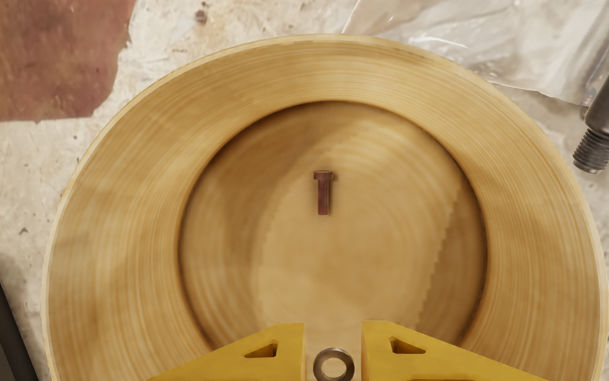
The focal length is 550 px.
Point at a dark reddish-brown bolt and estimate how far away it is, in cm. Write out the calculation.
Location: (322, 195)
Edges: (322, 170), (322, 215)
Size in pixels = 215 − 170 = 45 px
Real size ≈ 1.9 cm
Depth = focal length × real size ÷ size in pixels = 550 × 1.9 ÷ 45 = 23.2 cm
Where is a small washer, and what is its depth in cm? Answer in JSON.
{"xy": [317, 363], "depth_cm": 9.5}
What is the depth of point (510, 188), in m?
0.181
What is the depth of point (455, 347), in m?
0.079
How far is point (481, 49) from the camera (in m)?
0.191
